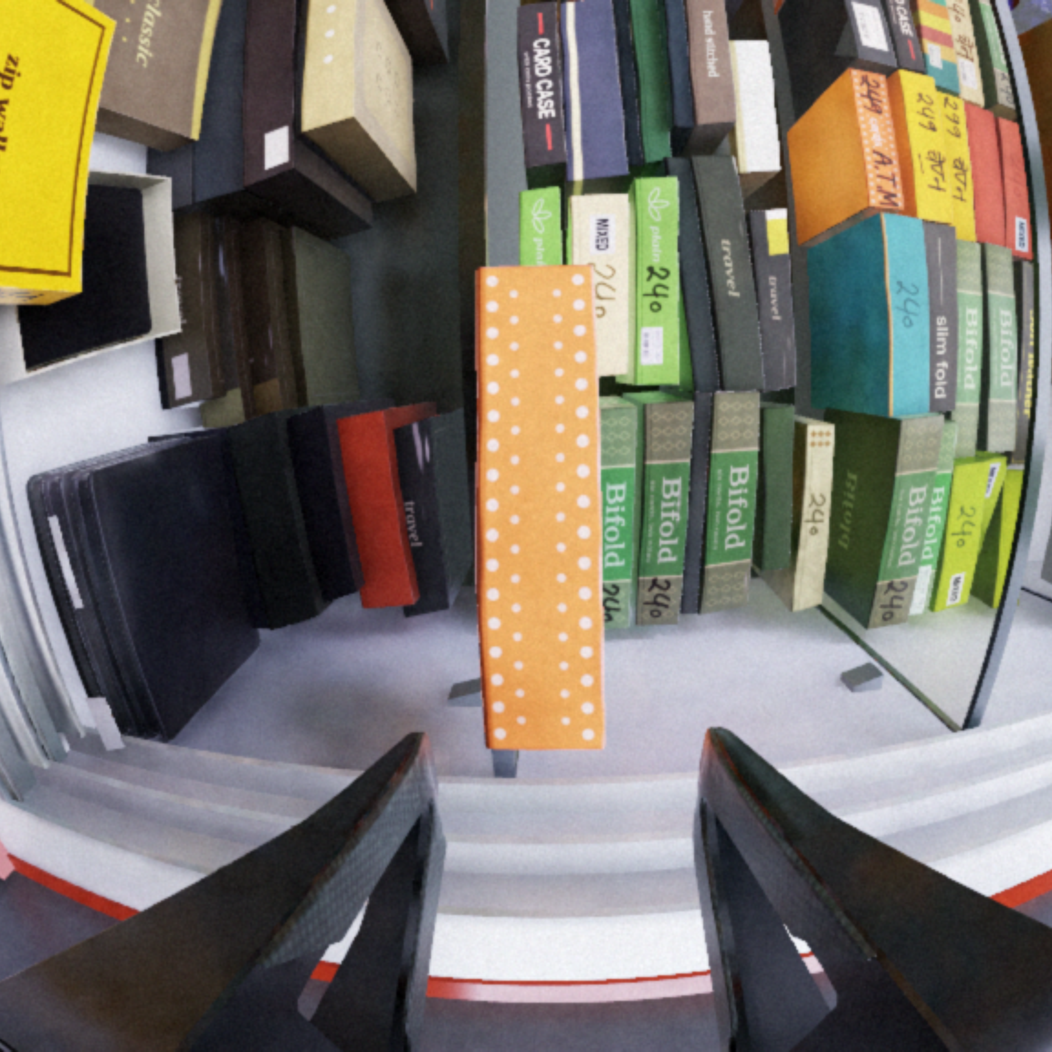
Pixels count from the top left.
The estimated width of the box seen at x=550, y=353 is 1.1 inches.
In camera coordinates, the box seen at x=550, y=353 has a depth of 5.0 inches.
Straight-line distance, the beige box seen at x=349, y=101 to the box seen at x=550, y=353: 8.8 inches.
